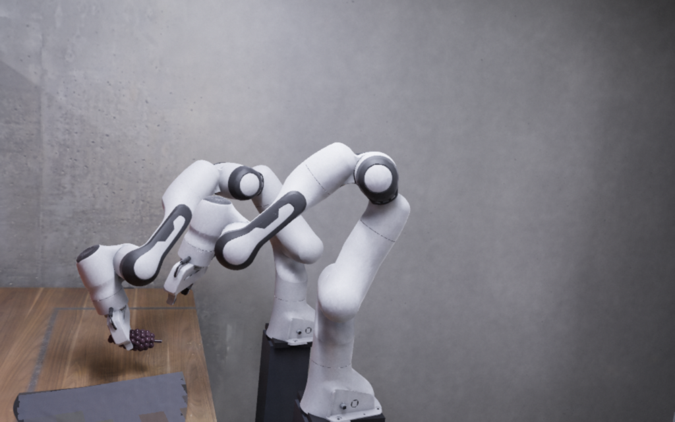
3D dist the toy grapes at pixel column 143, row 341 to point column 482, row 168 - 1.69 meters.
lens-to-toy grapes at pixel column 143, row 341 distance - 1.78 meters.
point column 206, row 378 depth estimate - 1.85 meters.
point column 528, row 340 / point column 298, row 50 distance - 1.76 meters.
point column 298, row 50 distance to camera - 2.52 meters.
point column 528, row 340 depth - 3.08 meters.
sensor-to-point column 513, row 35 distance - 2.75 meters.
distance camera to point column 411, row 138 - 2.72 meters.
